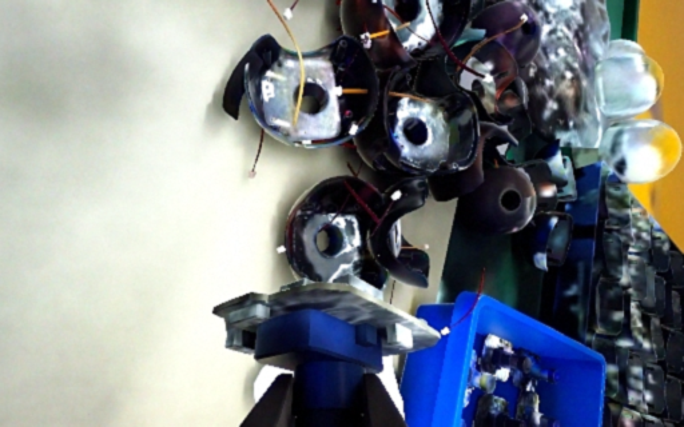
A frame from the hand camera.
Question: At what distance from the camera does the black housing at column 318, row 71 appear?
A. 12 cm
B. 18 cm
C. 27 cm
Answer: C.

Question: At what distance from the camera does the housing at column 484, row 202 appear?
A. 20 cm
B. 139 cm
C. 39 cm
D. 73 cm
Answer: C.

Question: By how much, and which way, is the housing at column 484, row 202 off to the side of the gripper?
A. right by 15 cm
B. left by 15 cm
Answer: A.

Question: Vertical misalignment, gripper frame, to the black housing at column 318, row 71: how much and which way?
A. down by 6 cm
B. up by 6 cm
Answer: B.

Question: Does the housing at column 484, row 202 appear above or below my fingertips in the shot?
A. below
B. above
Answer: B.

